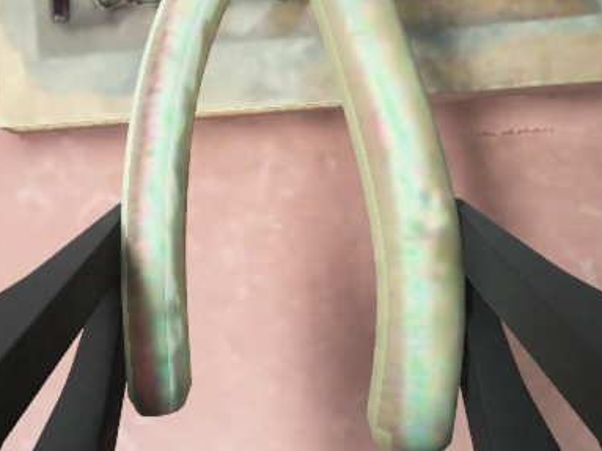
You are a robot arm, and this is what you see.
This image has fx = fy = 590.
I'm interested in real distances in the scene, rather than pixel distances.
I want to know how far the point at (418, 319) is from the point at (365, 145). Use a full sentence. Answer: From the point at (418, 319) to the point at (365, 145) it is 3.2 cm.
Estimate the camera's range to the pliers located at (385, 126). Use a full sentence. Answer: Looking through the camera, the pliers located at (385, 126) are about 10.3 cm away.
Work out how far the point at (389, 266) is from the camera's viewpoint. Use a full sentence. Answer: From the viewpoint of this photo, the point at (389, 266) is 10.5 cm away.
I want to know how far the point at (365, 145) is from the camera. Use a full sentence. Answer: The depth of the point at (365, 145) is 10.6 cm.
